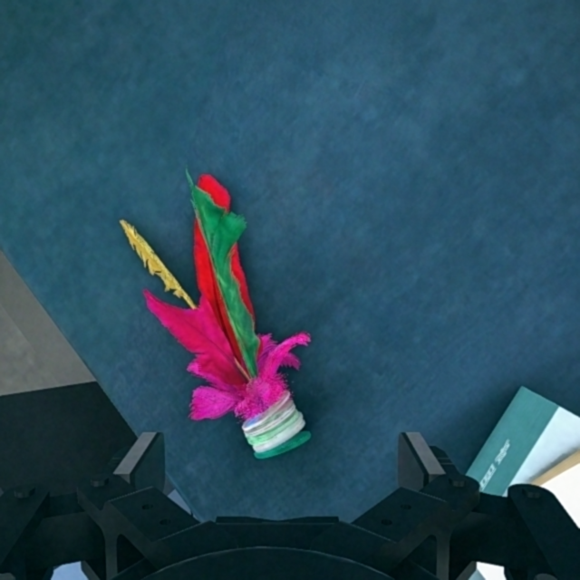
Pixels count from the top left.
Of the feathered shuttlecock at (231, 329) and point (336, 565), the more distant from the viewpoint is the feathered shuttlecock at (231, 329).
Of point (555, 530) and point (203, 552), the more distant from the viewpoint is point (555, 530).
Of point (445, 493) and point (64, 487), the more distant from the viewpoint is point (64, 487).
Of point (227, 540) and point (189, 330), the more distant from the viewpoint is point (189, 330).
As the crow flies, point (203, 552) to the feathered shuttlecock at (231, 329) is 261 mm.
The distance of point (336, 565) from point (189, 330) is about 282 mm.
